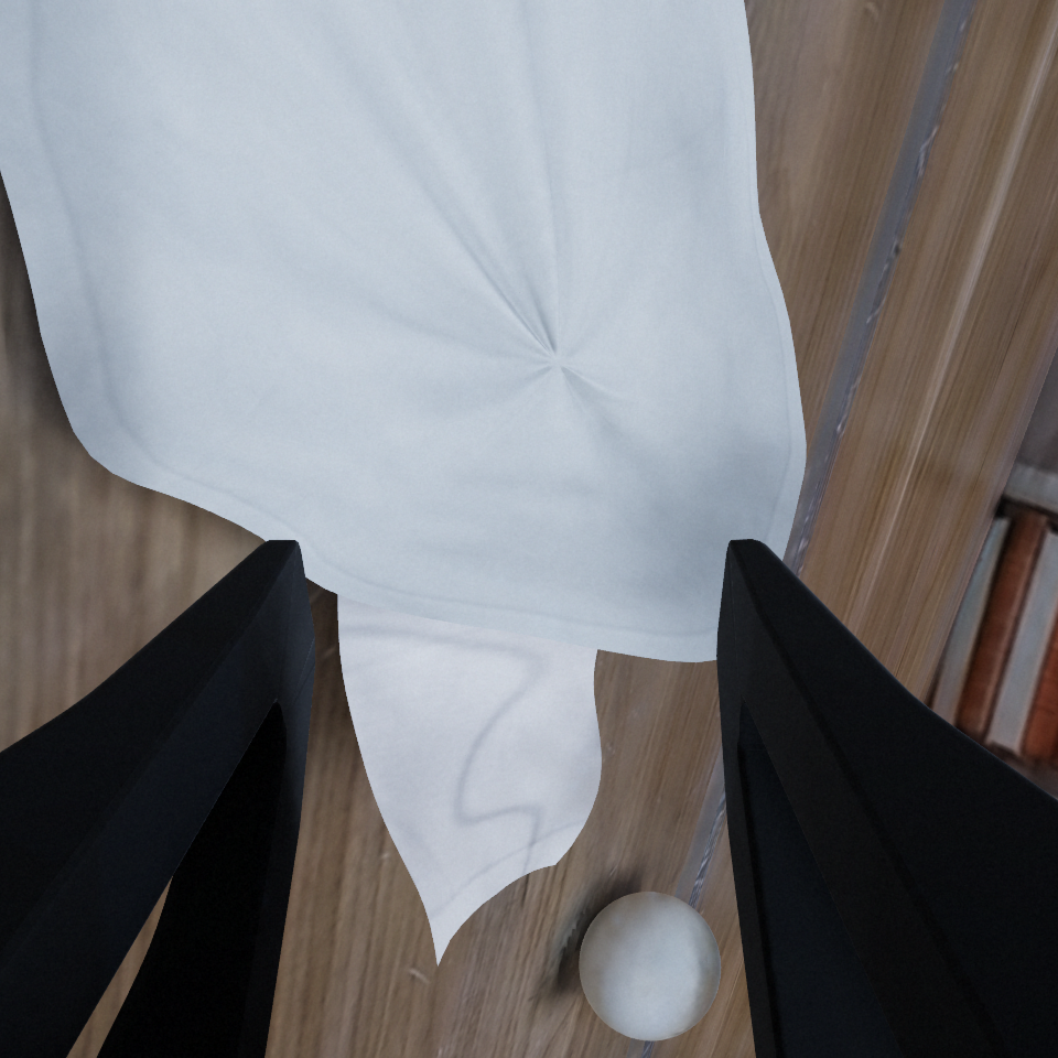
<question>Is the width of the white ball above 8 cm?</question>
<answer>No</answer>
